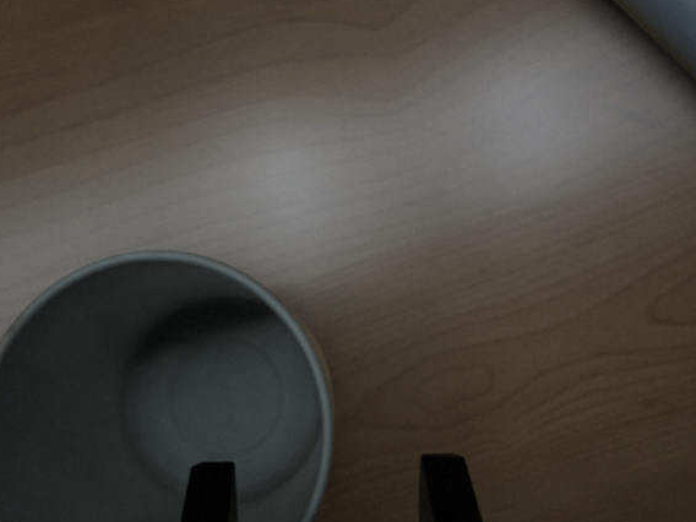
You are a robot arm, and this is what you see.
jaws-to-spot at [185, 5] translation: 4.2 centimeters to the left, then 6.0 centimeters up, then 16.3 centimeters forward
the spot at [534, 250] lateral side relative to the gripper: right
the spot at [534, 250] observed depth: 28.6 centimeters
